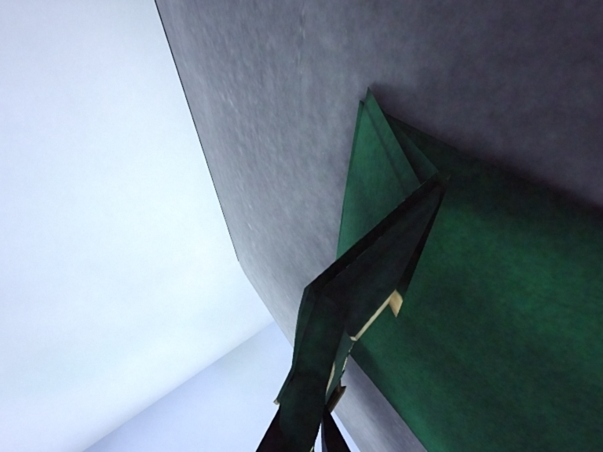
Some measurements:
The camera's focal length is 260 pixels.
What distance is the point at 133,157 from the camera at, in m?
0.501 m

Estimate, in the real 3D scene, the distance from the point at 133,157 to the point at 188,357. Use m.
1.004 m

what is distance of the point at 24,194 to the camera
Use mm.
437 mm

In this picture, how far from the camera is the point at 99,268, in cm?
61.3 cm

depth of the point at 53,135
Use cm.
41.1 cm

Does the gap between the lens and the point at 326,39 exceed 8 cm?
Yes

